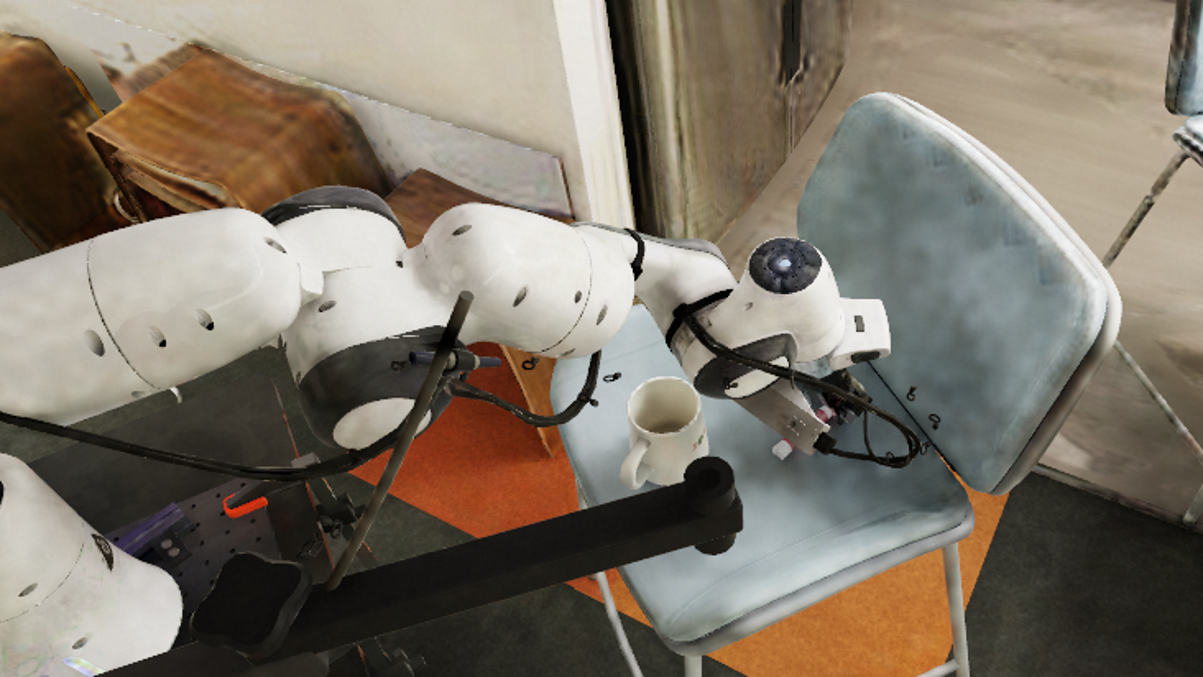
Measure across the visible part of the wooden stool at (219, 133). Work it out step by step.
Physical size ≈ 55.2 cm
Opposite edges: (93, 148), (356, 117)
Size in the image = √((356 − 93)² + (148 − 117)²) = 265 px
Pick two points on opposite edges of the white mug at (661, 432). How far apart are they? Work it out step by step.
Physical size ≈ 9.4 cm
Opposite edges: (627, 432), (706, 432)
Size in the image = 706 − 627 = 79 px
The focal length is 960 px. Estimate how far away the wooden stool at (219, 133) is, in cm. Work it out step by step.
Depth = focal length × physical size / size in the image = 960 × 55.2 / 265 = 200.0 cm
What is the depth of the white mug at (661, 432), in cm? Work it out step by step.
Depth = focal length × physical size / size in the image = 960 × 9.4 / 79 = 114.2 cm
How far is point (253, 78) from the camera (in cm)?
203.1
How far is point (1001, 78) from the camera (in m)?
2.681
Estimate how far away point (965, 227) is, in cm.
108.3
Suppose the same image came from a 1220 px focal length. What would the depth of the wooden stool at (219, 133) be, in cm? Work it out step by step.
Depth = focal length × physical size / size in the image = 1220 × 55.2 / 265 = 254.1 cm
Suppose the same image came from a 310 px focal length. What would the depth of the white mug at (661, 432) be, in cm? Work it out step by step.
Depth = focal length × physical size / size in the image = 310 × 9.4 / 79 = 36.9 cm
